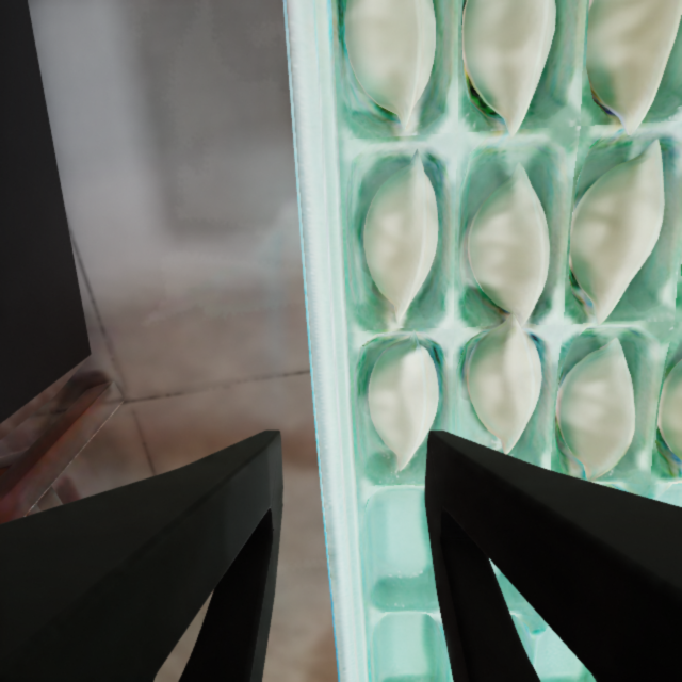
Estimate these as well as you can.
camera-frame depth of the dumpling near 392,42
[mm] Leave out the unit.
151
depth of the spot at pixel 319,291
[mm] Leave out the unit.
166
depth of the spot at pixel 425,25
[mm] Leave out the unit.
149
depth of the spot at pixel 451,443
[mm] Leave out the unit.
77
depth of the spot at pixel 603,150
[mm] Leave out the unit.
175
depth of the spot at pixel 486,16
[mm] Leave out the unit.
152
